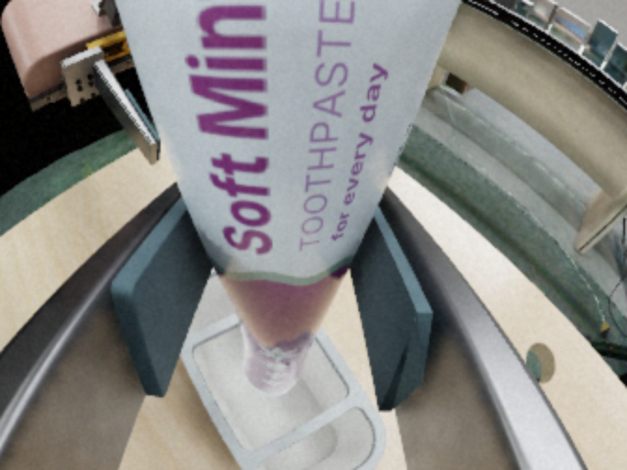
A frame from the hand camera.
Prompt: Say which is more distant from the camera: the spot at pixel (77, 140) or the spot at pixel (243, 398).
Response: spot at pixel (77, 140)

Prompt: What's the depth to the spot at pixel (124, 191), in cm? A rough figure will do.
Response: 37

Prompt: Who is nearer to the camera, the spot at pixel (517, 239) or the spot at pixel (476, 172)?
Response: spot at pixel (517, 239)

